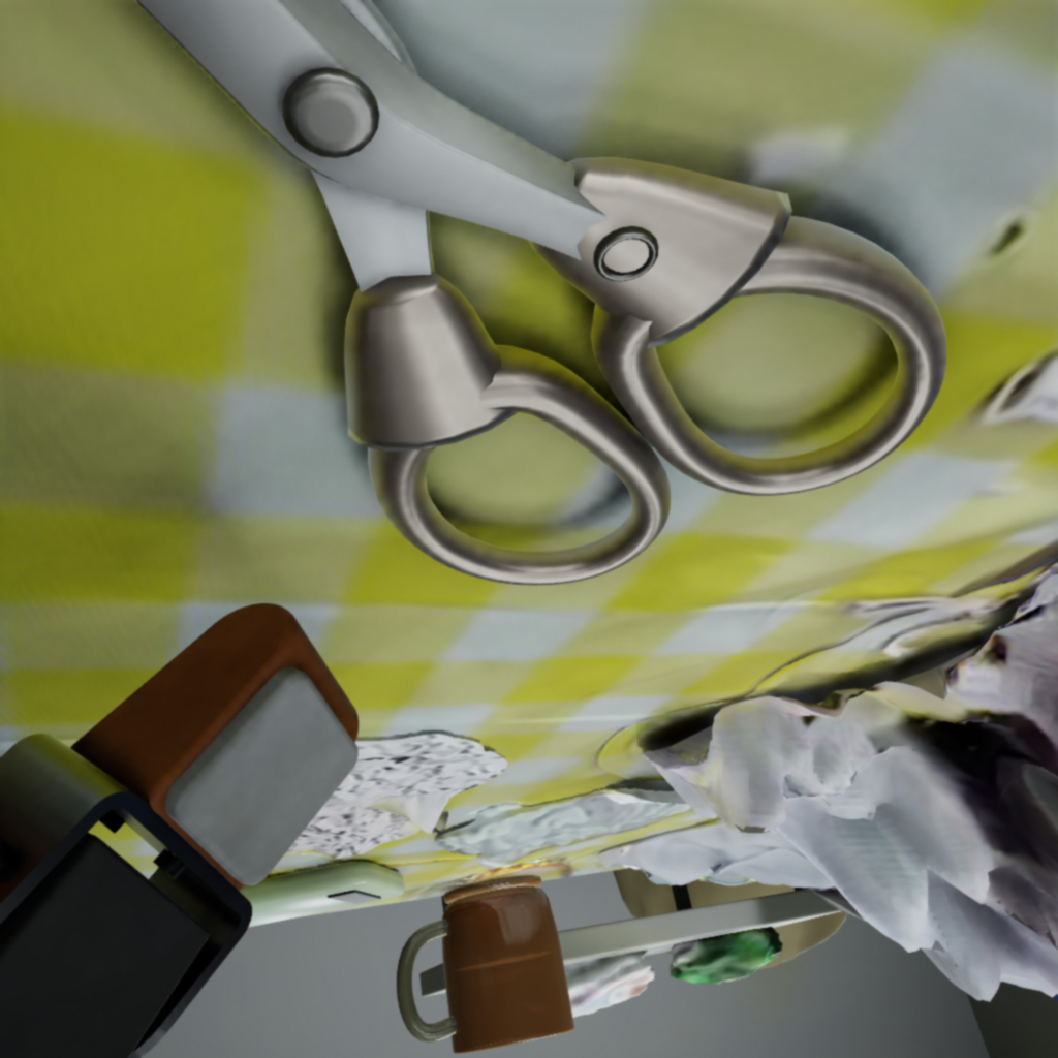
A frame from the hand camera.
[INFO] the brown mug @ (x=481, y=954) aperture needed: 105 millimeters.
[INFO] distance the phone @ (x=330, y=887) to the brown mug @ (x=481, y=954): 179 millimeters.
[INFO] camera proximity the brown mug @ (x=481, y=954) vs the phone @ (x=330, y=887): The phone.
